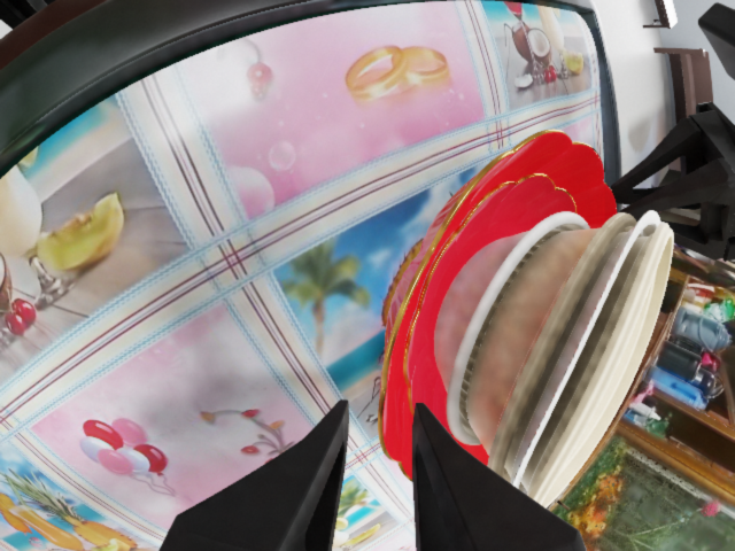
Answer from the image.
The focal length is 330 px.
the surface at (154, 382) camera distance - 4in
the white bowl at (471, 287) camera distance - 5in
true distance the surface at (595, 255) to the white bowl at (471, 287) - 2in
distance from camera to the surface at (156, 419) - 5in
